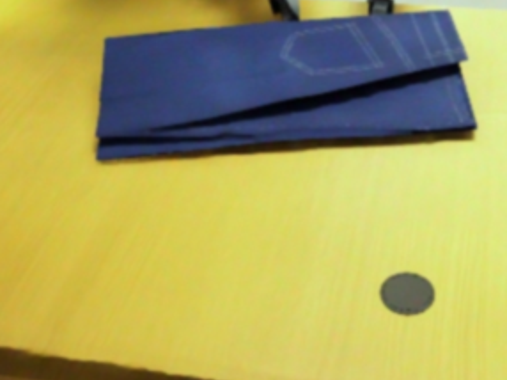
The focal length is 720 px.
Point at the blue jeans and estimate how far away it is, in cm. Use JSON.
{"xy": [412, 64], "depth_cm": 100.6}
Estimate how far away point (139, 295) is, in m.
0.767
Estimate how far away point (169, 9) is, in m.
1.255
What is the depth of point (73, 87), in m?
1.073
